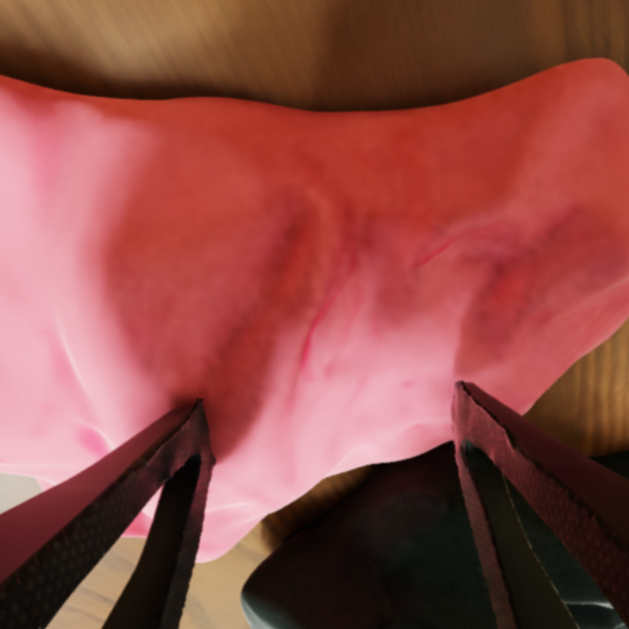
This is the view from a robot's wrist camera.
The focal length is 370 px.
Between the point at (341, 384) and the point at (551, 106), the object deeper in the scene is the point at (341, 384).
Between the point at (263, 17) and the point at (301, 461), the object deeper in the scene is the point at (301, 461).
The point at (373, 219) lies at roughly 84 mm from the camera.
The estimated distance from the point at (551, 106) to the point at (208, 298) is 85 mm.
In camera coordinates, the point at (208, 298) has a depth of 74 mm.
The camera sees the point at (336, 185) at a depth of 85 mm.
